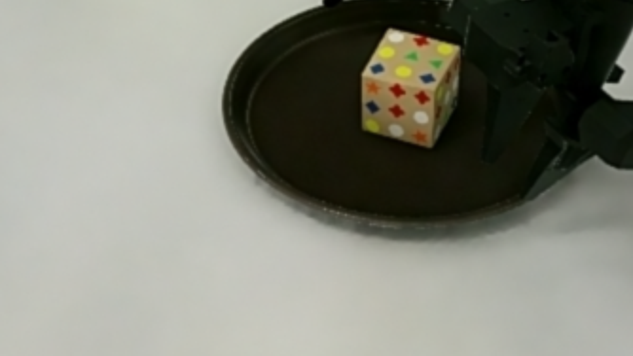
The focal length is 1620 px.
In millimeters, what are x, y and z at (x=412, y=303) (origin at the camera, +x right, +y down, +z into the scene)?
(63, 83, 1068)

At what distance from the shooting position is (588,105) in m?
1.04

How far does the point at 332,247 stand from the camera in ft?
3.63

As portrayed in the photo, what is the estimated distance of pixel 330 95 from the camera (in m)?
1.23

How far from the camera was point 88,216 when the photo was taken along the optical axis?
1.13m

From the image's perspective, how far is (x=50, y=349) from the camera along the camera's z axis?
3.396 feet

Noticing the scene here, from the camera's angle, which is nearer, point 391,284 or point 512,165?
point 391,284

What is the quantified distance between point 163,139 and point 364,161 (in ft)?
0.49

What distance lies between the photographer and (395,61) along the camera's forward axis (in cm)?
116.6

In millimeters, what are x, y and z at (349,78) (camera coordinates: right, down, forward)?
(26, -77, 1244)

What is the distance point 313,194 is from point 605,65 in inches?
9.10

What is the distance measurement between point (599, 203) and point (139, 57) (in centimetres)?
37.8

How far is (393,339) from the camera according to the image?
104.4 centimetres

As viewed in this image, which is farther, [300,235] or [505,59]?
[300,235]

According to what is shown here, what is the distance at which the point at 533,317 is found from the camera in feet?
3.48

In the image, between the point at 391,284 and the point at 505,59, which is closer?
the point at 505,59

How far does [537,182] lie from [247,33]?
1.055 ft
